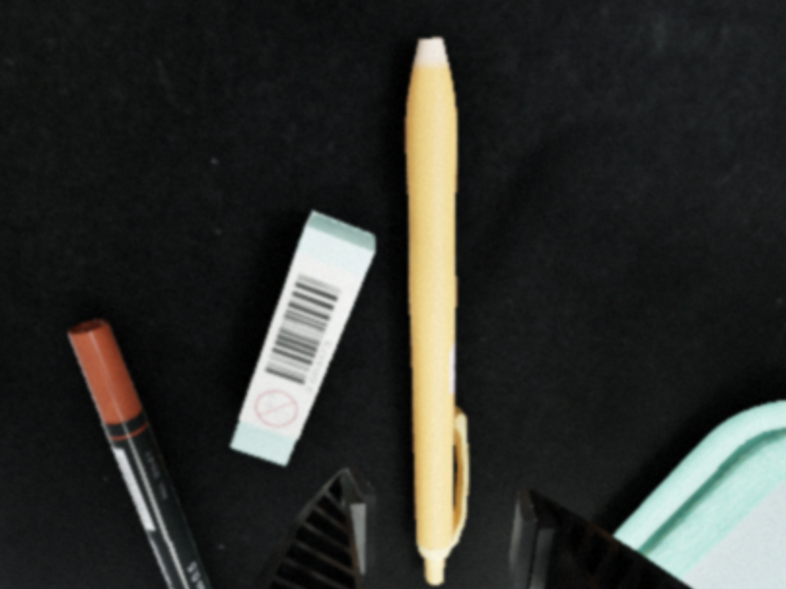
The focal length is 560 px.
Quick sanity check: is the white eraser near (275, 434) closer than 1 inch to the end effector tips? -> no
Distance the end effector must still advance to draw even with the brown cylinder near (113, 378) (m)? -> 0.043 meters
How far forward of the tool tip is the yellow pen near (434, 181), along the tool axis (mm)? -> 36 millimeters
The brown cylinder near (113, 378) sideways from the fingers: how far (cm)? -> 6.9 centimeters left
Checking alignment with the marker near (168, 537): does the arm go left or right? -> left
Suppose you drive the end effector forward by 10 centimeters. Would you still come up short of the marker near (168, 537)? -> no
